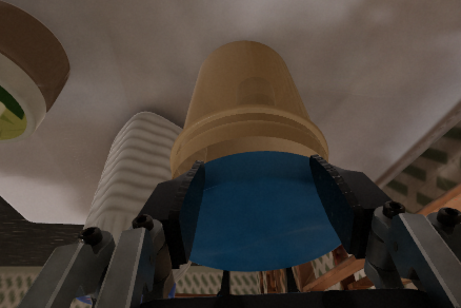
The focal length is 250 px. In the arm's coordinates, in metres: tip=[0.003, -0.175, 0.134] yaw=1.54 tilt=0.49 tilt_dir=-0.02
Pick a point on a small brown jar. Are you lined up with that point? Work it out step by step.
Small brown jar: at (44, 50)
Spot straight below the gripper: (252, 122)
Gap right in the picture ≈ -0.178 m
Gap up in the picture ≈ 0.002 m
Picture right, in the arm's axes = (cos(yaw), sin(yaw)) = (cos(1.54), sin(1.54)) = (0.031, 1.000)
Picture up, in the arm's axes = (-sin(yaw), cos(yaw)) = (-1.000, 0.031)
Move = gap right * picture right + gap up * picture up = -0.178 * (0.031, 1.000) + 0.002 * (-1.000, 0.031) = (-0.008, -0.178) m
Goal = tip + move = (0.003, -0.175) + (-0.008, -0.178) = (-0.005, -0.353) m
Length of the move = sqrt((-0.008)^2 + (-0.178)^2) = 0.178 m
Lined up (within 0.02 m)? 0.178 >= 0.02, so no
